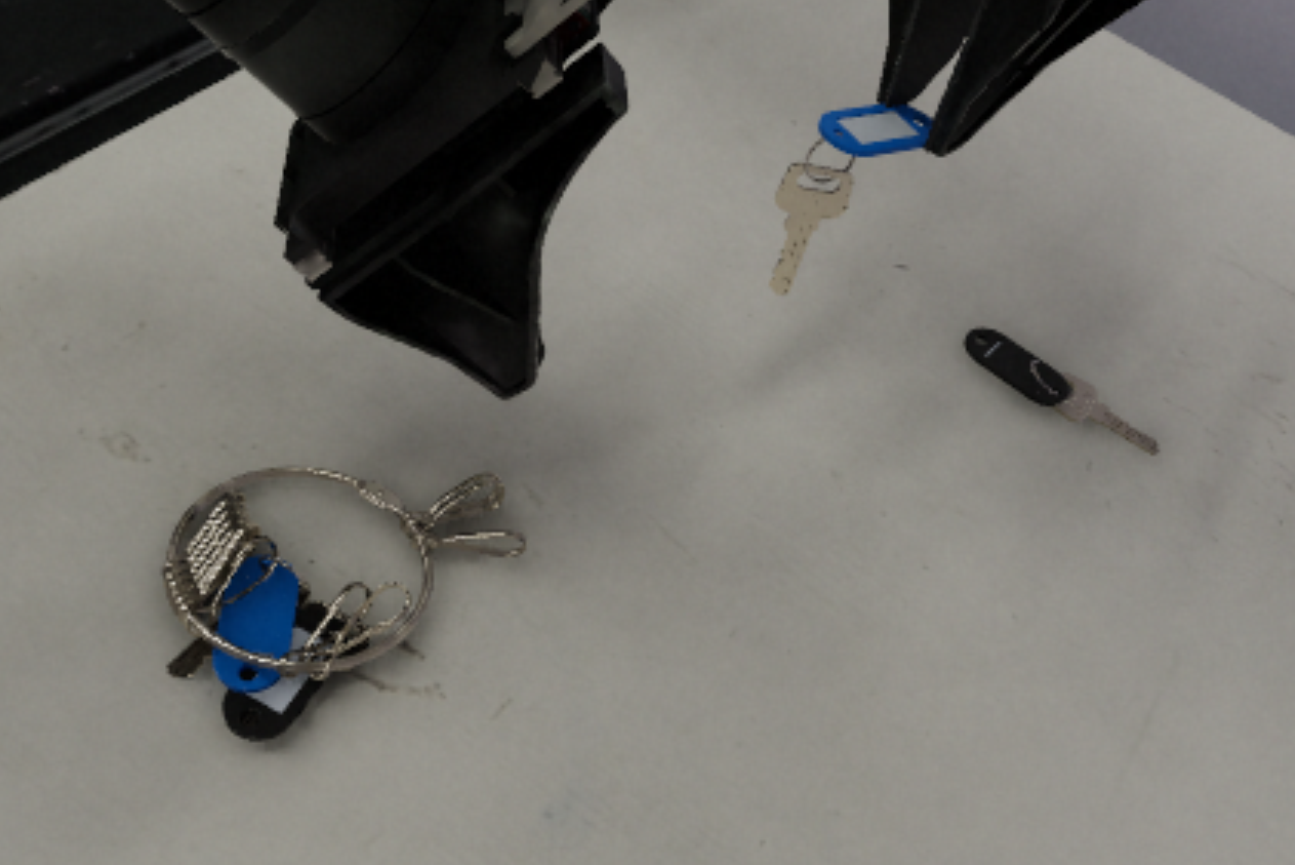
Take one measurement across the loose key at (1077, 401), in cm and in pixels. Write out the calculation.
Actual size ~ 9.1 cm
Opposite edges: (965, 338), (1156, 446)
Size in the image = sqrt((1156 - 965)**2 + (446 - 338)**2) = 219 px
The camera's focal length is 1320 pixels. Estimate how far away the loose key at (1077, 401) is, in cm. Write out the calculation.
Distance = focal length * actual size / size in the image = 1320 * 9.1 / 219 = 54.8 cm
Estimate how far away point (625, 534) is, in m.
0.468
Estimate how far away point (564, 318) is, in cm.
52.4
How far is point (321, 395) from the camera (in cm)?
47.3
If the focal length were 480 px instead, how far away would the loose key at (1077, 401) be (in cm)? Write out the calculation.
Distance = focal length * actual size / size in the image = 480 * 9.1 / 219 = 19.9 cm
